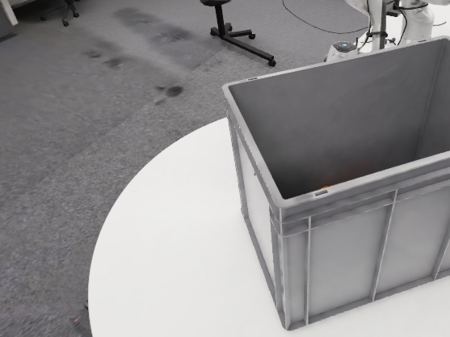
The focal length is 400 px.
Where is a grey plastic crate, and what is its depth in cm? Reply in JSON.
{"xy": [426, 149], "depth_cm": 120.4}
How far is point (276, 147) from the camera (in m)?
1.07
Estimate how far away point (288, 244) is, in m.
0.71
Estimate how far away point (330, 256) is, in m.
0.78
